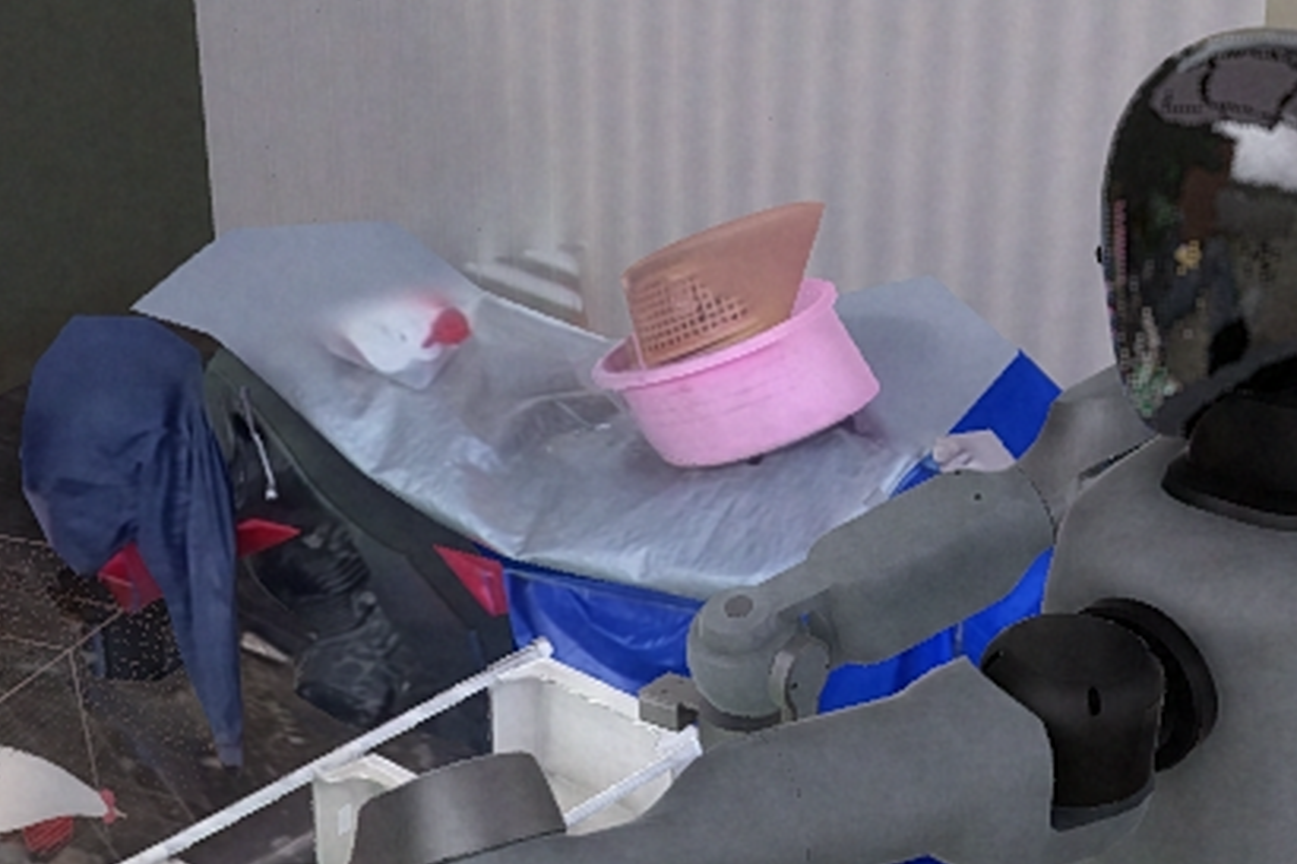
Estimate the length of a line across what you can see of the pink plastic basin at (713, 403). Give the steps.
Actual size ≈ 24.9 cm
Opposite edges: (631, 414), (853, 344)
Size in pixels = √((853 - 631)² + (414 - 344)²) = 233 px
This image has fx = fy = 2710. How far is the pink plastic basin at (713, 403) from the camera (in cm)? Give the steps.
Depth = focal length · actual size / size in pixels = 2710 · 24.9 / 233 = 289.6 cm
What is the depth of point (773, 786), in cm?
140.4
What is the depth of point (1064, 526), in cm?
159.5
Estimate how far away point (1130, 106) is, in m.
1.525
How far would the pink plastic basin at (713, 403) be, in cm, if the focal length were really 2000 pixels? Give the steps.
Depth = focal length · actual size / size in pixels = 2000 · 24.9 / 233 = 213.7 cm
